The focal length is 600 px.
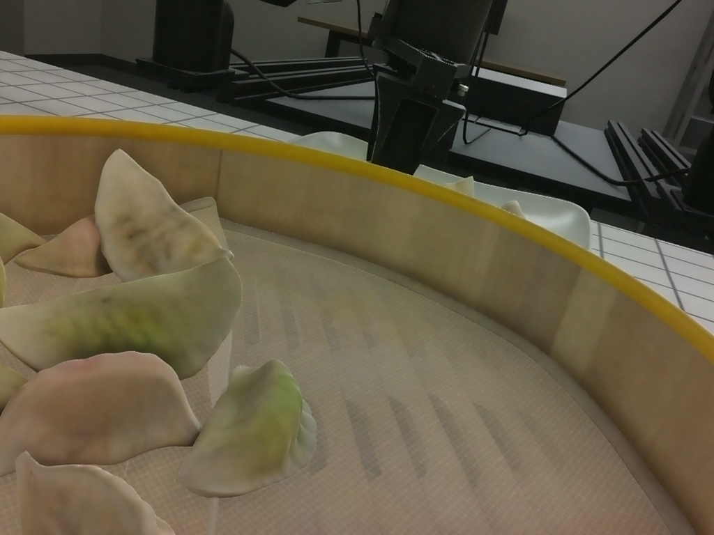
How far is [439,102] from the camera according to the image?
34.8 cm

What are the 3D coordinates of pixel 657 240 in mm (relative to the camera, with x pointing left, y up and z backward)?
(-255, 23, -509)

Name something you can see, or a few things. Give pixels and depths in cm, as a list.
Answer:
- green dumpling (245, 425): 13.5 cm
- black cable (574, 154): 90.0 cm

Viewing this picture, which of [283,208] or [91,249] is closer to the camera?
[91,249]

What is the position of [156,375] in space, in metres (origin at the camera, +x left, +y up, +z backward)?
(0.046, -0.025, -0.139)

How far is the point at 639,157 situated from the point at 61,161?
0.877m

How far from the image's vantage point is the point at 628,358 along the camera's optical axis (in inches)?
7.17

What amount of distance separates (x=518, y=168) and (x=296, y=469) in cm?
66.1

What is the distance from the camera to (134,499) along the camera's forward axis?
9.3 centimetres

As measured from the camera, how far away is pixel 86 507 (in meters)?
0.099

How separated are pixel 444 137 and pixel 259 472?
65.7 centimetres

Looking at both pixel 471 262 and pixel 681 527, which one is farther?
pixel 471 262

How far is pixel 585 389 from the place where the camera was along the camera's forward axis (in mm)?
199

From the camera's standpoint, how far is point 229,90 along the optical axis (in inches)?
29.58

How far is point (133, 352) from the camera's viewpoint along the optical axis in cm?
14.3

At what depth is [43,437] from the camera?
0.129m

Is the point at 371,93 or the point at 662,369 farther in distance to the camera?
the point at 371,93

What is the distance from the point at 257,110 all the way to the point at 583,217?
1.994 ft
